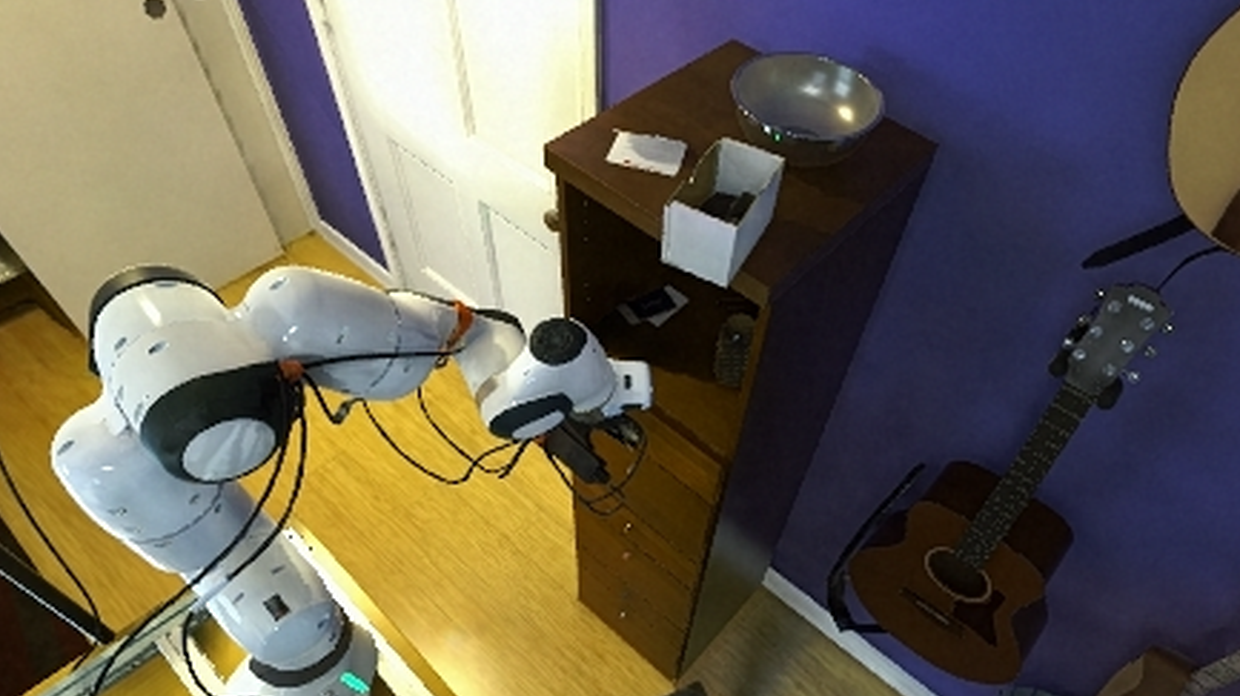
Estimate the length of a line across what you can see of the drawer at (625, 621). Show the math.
True span ≈ 35.1 cm
Edge pixels: (578, 579), (677, 667)
Span in pixels = √((677 − 578)² + (667 − 579)²) = 132 px
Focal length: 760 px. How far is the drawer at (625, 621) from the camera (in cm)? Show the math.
Distance = focal length × true span ÷ span in pixels = 760 × 35.1 ÷ 132 = 202.1 cm
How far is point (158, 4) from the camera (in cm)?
210.8
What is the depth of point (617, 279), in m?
1.293
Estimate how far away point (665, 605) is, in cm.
173.2
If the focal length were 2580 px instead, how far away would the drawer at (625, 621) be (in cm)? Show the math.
Distance = focal length × true span ÷ span in pixels = 2580 × 35.1 ÷ 132 = 686.0 cm
